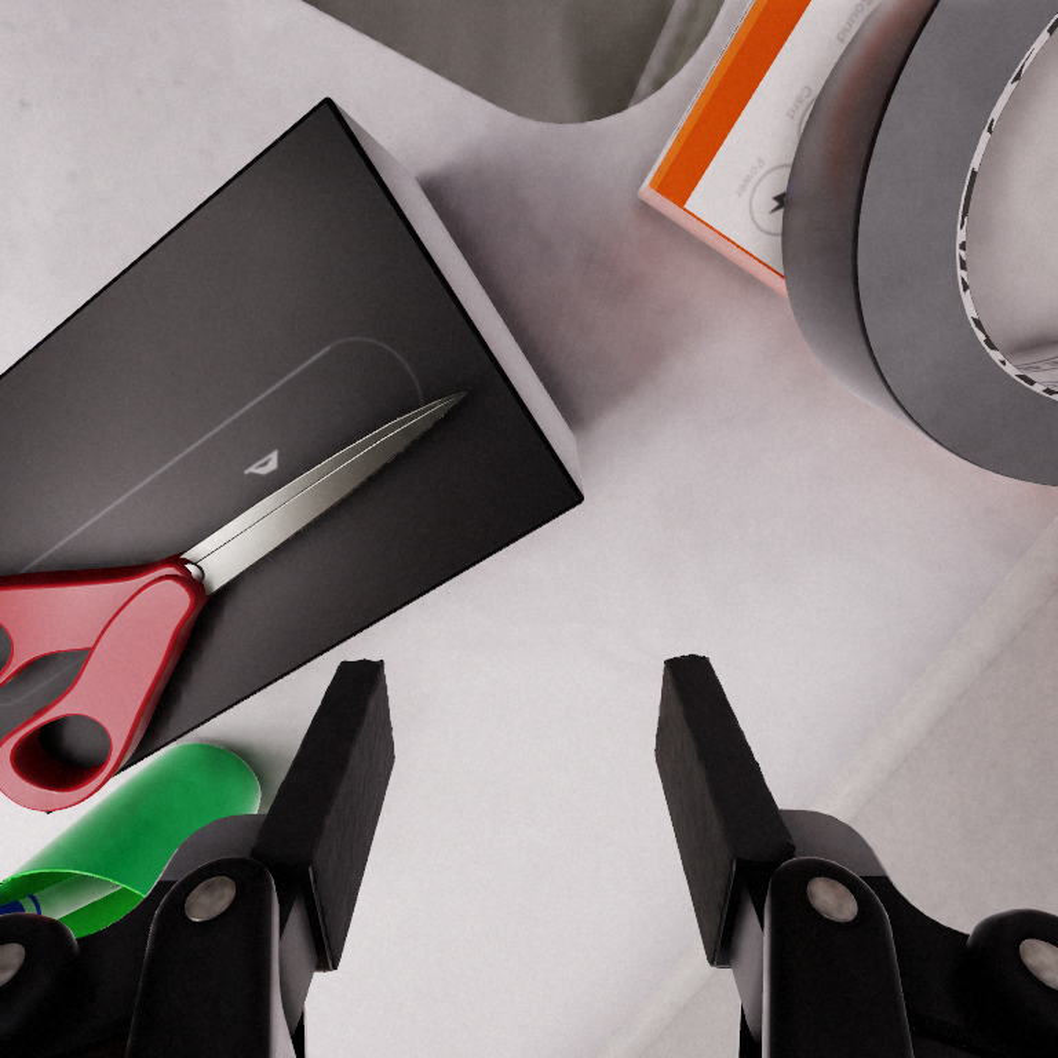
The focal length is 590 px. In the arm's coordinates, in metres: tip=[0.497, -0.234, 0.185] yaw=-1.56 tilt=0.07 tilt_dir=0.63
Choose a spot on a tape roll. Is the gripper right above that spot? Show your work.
Tape roll: at (868, 258)
Spot straight below the gripper: (539, 500)
Gap right in the picture ≈ 0.063 m
Gap up in the picture ≈ 0.078 m
Picture right, in the arm's axes = (cos(yaw), sin(yaw)) = (cos(-1.56), sin(-1.56)) = (0.011, -1.000)
Picture up, in the arm's axes = (-sin(yaw), cos(yaw)) = (1.000, 0.011)
Move = gap right × picture right + gap up × picture up = 0.063 × (0.011, -1.000) + 0.078 × (1.000, 0.011) = (0.079, -0.062) m
Target = tip + move = (0.497, -0.234) + (0.079, -0.062) = (0.576, -0.296) m
Length of the move = √(0.079² + (-0.062)²) = 0.100 m
Lined up (within 0.02 m)? 0.100 ≥ 0.02, so no
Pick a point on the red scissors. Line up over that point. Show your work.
Red scissors: at (127, 688)
Spot straight below the gripper: (539, 500)
Gap right in the picture ≈ -0.107 m
Gap up in the picture ≈ -0.024 m
Picture right, in the arm's axes = (cos(yaw), sin(yaw)) = (cos(-1.56), sin(-1.56)) = (0.011, -1.000)
Picture up, in the arm's axes = (-sin(yaw), cos(yaw)) = (1.000, 0.011)
Move = gap right × picture right + gap up × picture up = -0.107 × (0.011, -1.000) + (-0.024) × (1.000, 0.011) = (-0.025, 0.107) m
Target = tip + move = (0.497, -0.234) + (-0.025, 0.107) = (0.472, -0.127) m
Length of the move = √((-0.025)² + 0.107²) = 0.110 m
Lined up already (within 0.02 m)? 0.110 ≥ 0.02, so no
